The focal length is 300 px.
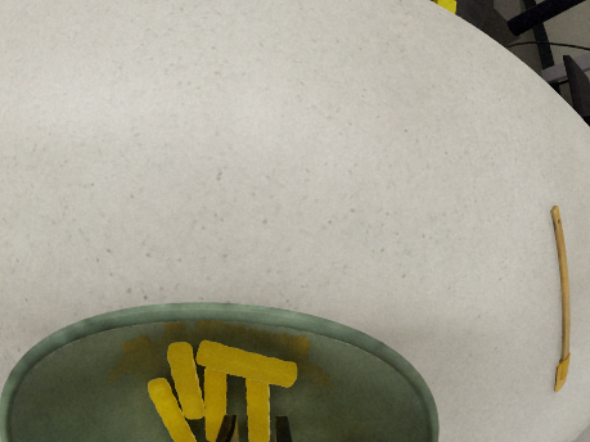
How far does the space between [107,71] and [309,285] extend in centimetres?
16.8

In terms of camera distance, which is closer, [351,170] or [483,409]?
[351,170]

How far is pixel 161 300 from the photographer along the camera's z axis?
0.14 meters

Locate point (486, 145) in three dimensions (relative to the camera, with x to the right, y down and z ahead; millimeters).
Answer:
(151, -58, 193)

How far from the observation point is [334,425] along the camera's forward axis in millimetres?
131

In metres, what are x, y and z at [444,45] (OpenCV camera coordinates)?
(0.119, -0.135, 0.182)

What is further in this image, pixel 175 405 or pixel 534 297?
pixel 534 297

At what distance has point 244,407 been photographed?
14.4 centimetres

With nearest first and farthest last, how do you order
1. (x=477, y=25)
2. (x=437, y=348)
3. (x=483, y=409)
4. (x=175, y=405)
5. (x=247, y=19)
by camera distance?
1. (x=175, y=405)
2. (x=247, y=19)
3. (x=437, y=348)
4. (x=483, y=409)
5. (x=477, y=25)

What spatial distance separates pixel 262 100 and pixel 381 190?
8.4 centimetres

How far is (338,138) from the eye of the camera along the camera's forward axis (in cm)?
16.1

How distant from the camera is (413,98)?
17.4 centimetres

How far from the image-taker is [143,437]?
0.388 feet

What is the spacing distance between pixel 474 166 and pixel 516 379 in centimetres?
23.4

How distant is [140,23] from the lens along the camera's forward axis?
0.13 m

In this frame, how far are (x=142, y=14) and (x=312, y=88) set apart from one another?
11.5 centimetres

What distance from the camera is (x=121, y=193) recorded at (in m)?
0.13

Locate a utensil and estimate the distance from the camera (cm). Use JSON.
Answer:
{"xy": [564, 287], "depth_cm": 22.9}
